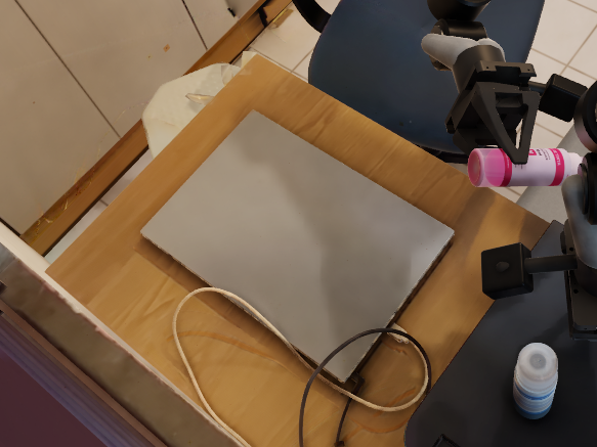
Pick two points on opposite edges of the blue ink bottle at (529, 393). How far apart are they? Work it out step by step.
Physical span ≈ 3.5 cm
Edges: (513, 391), (552, 397)
Span in pixels = √((552 - 513)² + (397 - 391)²) = 39 px
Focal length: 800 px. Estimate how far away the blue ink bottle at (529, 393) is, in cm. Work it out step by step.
Distance from the camera = focal length · physical span / span in pixels = 800 · 3.5 / 39 = 71.8 cm
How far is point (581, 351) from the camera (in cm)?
79.0
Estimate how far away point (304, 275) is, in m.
1.040
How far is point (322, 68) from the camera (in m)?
1.623
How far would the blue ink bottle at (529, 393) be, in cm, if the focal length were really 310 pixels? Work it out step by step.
Distance from the camera = focal length · physical span / span in pixels = 310 · 3.5 / 39 = 27.8 cm
